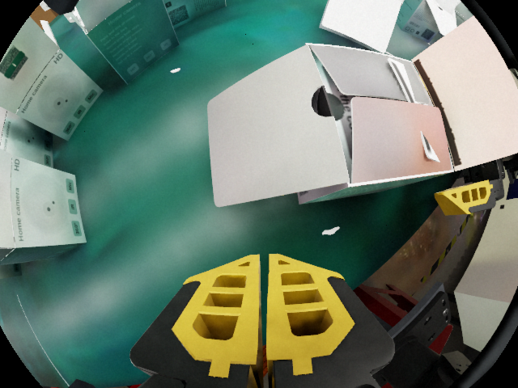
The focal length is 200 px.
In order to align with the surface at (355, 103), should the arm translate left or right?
right

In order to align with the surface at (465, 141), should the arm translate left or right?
right

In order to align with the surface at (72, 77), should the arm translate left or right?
left

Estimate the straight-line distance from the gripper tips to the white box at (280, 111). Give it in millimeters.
76

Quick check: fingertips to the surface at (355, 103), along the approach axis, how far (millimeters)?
20

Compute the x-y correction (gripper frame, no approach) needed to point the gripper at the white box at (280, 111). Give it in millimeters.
right by 8 / up by 63

